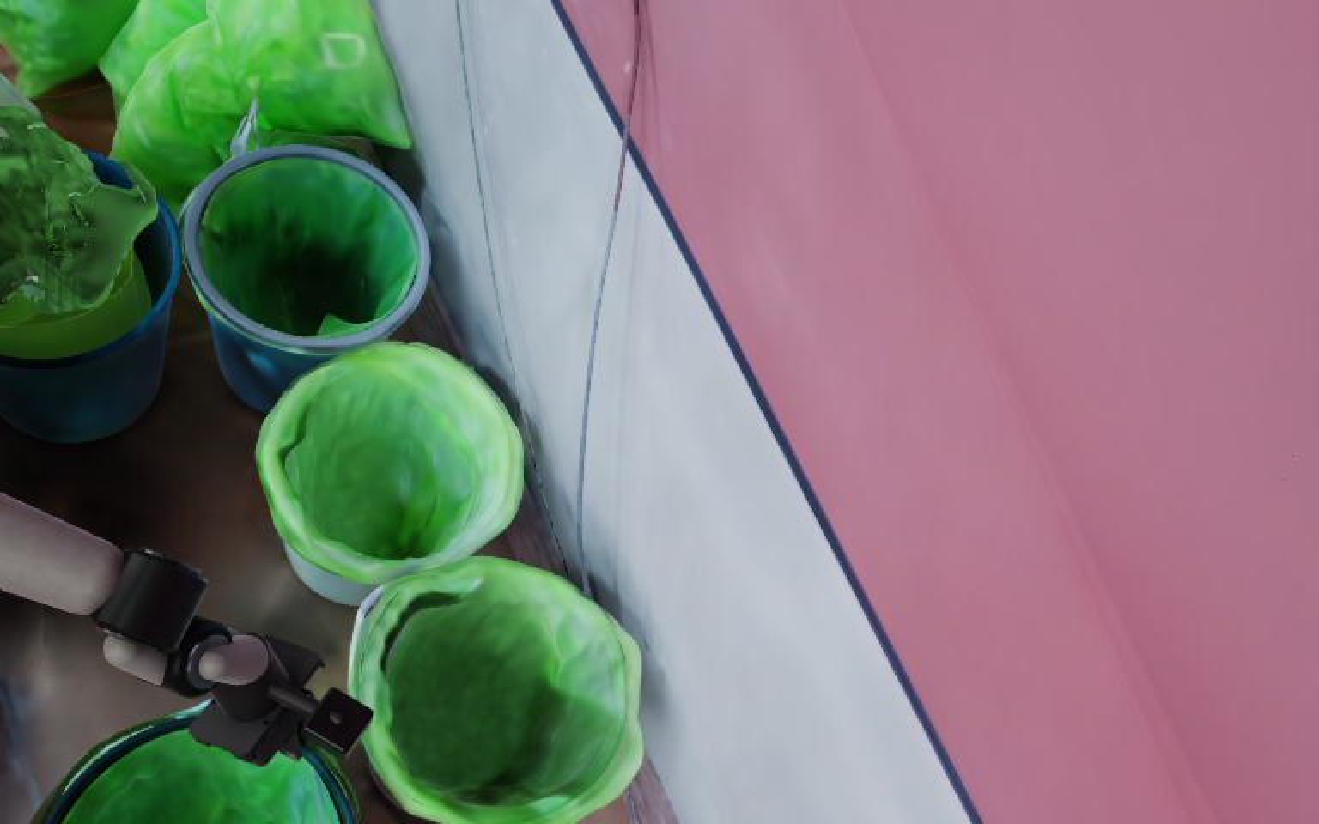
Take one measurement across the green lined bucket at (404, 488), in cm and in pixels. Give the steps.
Actual size ≈ 27.7 cm
Edge pixels: (271, 515), (507, 410)
Size in pixels = √((507 - 271)² + (515 - 410)²) = 258 px
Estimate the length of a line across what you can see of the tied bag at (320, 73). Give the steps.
Actual size ≈ 18.8 cm
Edge pixels: (233, 78), (394, 70)
Size in pixels = √((394 - 233)² + (78 - 70)²) = 161 px
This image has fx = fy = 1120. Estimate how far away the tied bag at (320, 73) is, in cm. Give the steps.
Distance = focal length × actual size / size in pixels = 1120 × 18.8 / 161 = 130.8 cm
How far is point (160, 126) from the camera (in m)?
1.344
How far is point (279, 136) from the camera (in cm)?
144.6
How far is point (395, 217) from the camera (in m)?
1.323
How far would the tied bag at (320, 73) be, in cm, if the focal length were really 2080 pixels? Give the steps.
Distance = focal length × actual size / size in pixels = 2080 × 18.8 / 161 = 242.9 cm
